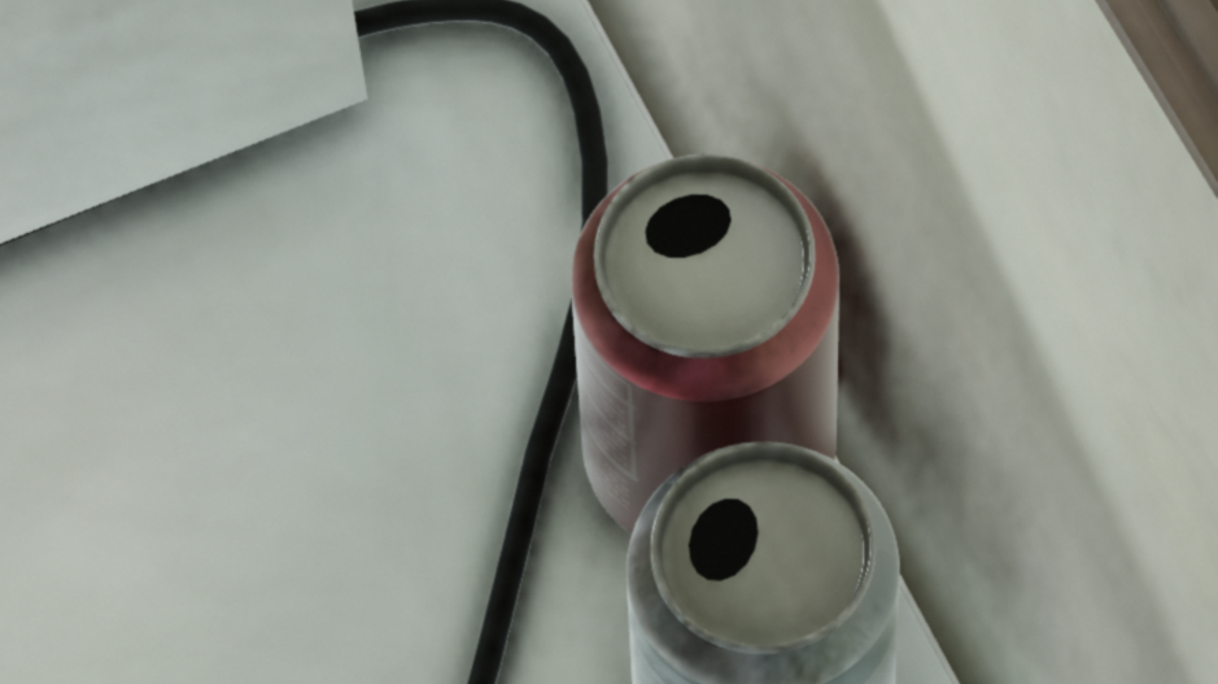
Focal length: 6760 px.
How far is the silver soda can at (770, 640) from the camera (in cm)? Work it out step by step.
True span ~ 6.5 cm
Edges: (629, 640), (896, 640)
Apparent span = 896 - 629 = 267 px
Distance = focal length * true span / apparent span = 6760 * 6.5 / 267 = 164.6 cm
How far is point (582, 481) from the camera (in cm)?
176.4
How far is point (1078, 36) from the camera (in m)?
1.371
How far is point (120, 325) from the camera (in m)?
1.788
